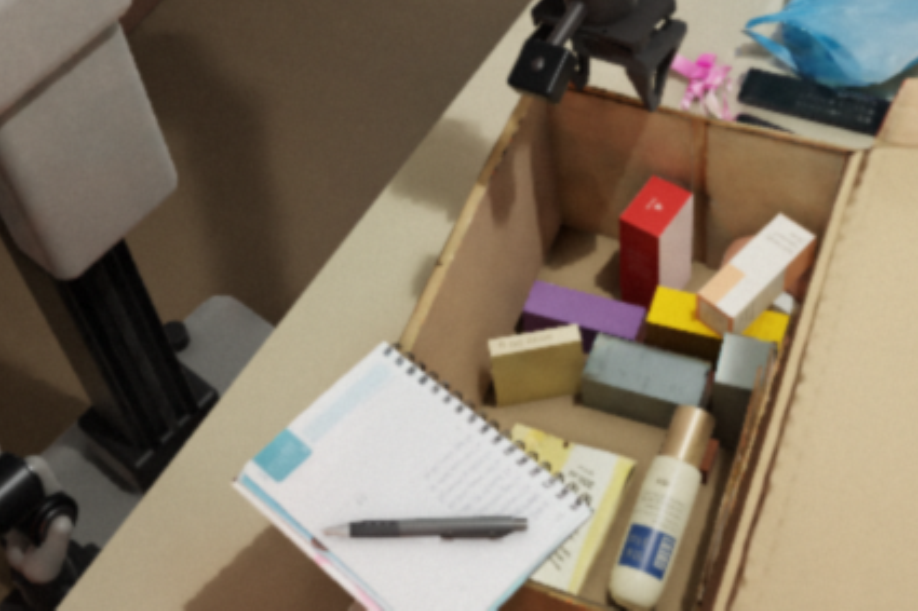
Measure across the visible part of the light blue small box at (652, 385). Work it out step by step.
Physical size ≈ 11.3 cm
Edges: (585, 368), (708, 400)
Size in the image = √((708 - 585)² + (400 - 368)²) = 127 px
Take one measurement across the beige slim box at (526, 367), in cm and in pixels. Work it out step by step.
Physical size ≈ 8.3 cm
Edges: (492, 374), (583, 357)
Size in the image = √((583 - 492)² + (374 - 357)²) = 93 px
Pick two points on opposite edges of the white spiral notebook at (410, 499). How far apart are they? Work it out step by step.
Physical size ≈ 17.1 cm
Edges: (337, 580), (487, 414)
Size in the image = √((487 - 337)² + (580 - 414)²) = 224 px
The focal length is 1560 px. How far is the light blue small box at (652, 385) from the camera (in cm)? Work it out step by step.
Distance = focal length × physical size / size in the image = 1560 × 11.3 / 127 = 138.8 cm
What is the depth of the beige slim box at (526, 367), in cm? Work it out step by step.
Distance = focal length × physical size / size in the image = 1560 × 8.3 / 93 = 139.2 cm
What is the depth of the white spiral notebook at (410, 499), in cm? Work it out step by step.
Distance = focal length × physical size / size in the image = 1560 × 17.1 / 224 = 119.1 cm
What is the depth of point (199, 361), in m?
2.26
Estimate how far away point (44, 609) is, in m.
1.59
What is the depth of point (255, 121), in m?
2.79
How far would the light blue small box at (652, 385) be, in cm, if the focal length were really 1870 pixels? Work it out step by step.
Distance = focal length × physical size / size in the image = 1870 × 11.3 / 127 = 166.4 cm
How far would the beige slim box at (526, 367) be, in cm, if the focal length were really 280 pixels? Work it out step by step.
Distance = focal length × physical size / size in the image = 280 × 8.3 / 93 = 25.0 cm
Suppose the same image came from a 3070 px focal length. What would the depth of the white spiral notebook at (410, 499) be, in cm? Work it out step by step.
Distance = focal length × physical size / size in the image = 3070 × 17.1 / 224 = 234.4 cm
